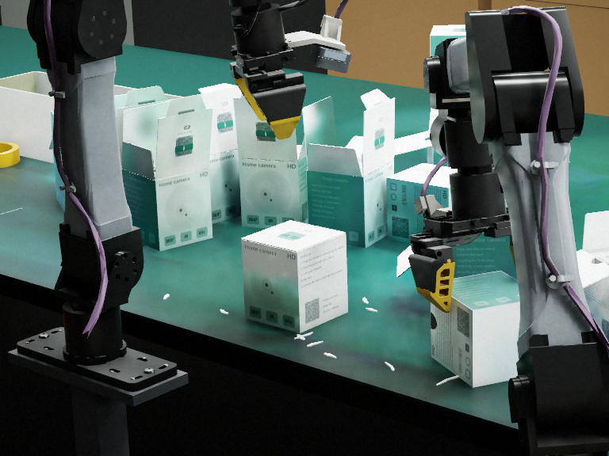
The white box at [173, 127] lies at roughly 2.19 m from the camera.
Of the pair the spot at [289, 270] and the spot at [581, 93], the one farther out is the spot at [289, 270].
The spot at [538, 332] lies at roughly 1.43 m from the camera.
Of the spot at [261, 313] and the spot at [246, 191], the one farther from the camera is the spot at [246, 191].
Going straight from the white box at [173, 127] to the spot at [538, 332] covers 0.88 m.
